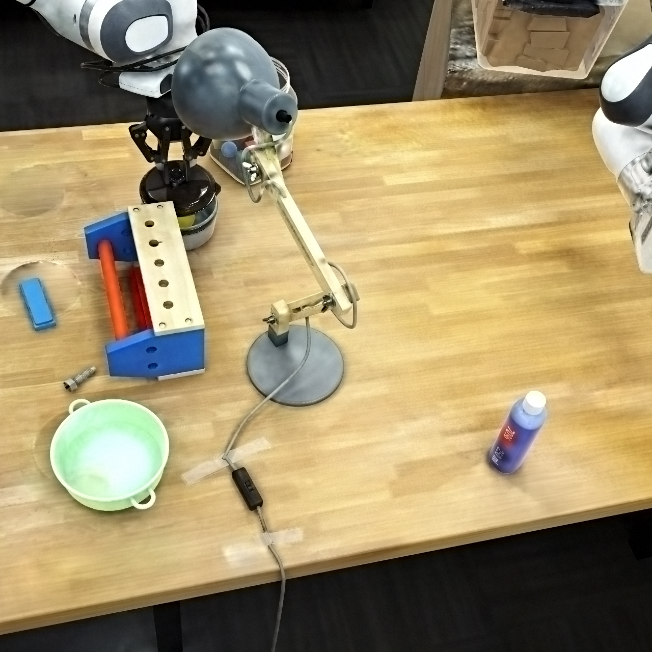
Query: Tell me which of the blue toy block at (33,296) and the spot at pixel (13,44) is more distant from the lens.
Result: the spot at pixel (13,44)
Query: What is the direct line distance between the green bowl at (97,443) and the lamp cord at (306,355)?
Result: 1.1 feet
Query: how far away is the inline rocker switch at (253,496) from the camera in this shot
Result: 4.1 feet
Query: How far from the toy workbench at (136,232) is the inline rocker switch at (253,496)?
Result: 1.4 feet
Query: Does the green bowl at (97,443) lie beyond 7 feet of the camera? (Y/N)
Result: N
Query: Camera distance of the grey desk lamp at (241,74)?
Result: 3.9 feet
